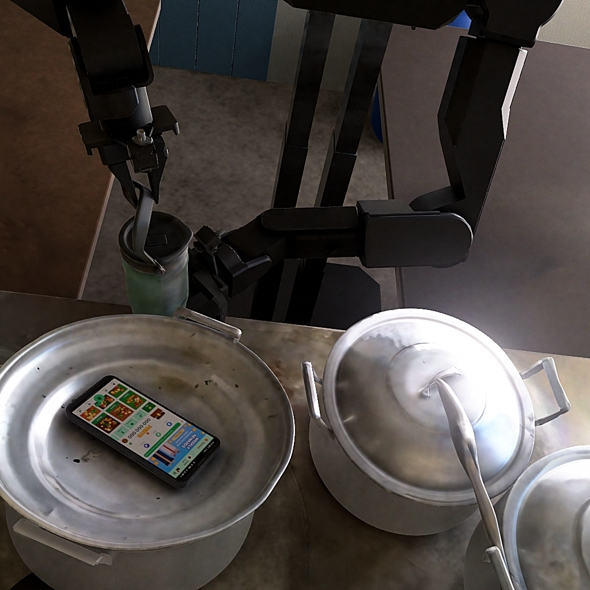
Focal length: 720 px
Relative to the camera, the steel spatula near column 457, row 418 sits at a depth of 31.8 inches.
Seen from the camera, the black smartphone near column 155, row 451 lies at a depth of 30.9 inches.
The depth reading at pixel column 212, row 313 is 39.4 inches.
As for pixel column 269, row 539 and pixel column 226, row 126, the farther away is pixel column 226, row 126.
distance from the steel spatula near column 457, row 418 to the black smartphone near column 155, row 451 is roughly 13.3 inches
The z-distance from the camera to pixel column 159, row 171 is 31.8 inches.
